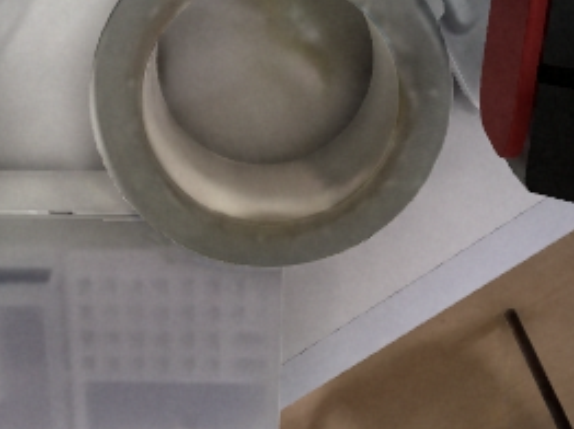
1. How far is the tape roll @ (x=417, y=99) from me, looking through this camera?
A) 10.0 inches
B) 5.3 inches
A
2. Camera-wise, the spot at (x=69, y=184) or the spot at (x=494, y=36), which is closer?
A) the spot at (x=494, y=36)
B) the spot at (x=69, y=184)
A
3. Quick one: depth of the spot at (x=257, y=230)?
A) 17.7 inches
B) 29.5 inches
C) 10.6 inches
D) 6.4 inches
C
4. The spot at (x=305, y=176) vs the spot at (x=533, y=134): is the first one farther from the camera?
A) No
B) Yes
B
